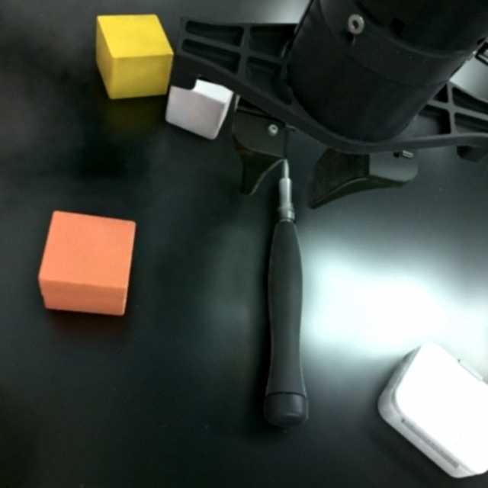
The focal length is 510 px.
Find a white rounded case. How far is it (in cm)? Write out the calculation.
Position in the image: (435, 396)
Opposite edges: (416, 446), (478, 373)
Size in pixels = √((478 − 416)² + (446 − 373)²) = 96 px
Real size ≈ 4.7 cm
Depth = focal length × real size ÷ size in pixels = 510 × 4.7 ÷ 96 = 25.0 cm
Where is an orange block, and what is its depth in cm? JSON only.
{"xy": [75, 268], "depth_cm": 20.7}
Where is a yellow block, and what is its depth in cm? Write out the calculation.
Position in the image: (139, 43)
Opposite edges: (133, 15), (135, 96)
Size in pixels = √((135 − 133)² + (96 − 15)²) = 81 px
Real size ≈ 4.6 cm
Depth = focal length × real size ÷ size in pixels = 510 × 4.6 ÷ 81 = 29.0 cm
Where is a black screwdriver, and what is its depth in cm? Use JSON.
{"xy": [284, 383], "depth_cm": 22.1}
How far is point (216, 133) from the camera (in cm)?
30.3
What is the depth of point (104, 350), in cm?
22.6
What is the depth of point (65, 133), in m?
0.28
